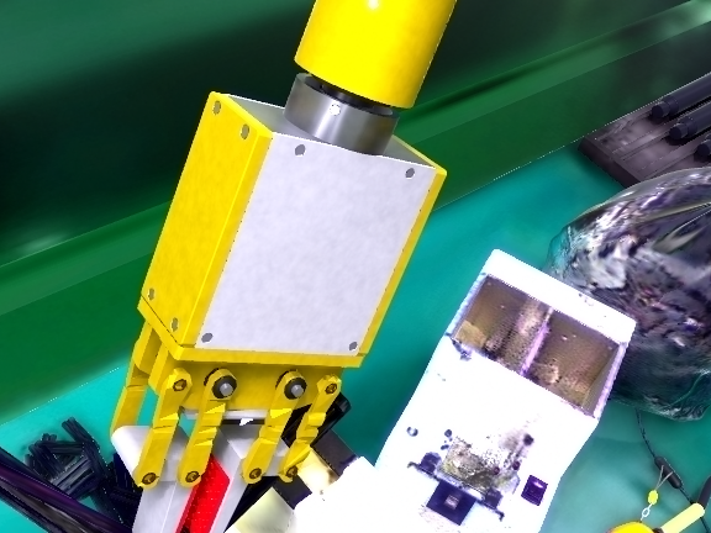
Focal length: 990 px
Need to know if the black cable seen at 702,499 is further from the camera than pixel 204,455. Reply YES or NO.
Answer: YES
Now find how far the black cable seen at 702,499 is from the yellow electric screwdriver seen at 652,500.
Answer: 4.9 cm
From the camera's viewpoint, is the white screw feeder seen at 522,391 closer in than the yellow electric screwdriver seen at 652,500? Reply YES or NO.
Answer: YES
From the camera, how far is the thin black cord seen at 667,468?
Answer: 84.4 cm
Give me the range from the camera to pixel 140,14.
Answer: 112.5 cm
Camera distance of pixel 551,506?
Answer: 80.1 cm
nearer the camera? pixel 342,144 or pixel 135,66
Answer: Pixel 342,144
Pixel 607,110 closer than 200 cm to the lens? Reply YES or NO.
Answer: YES
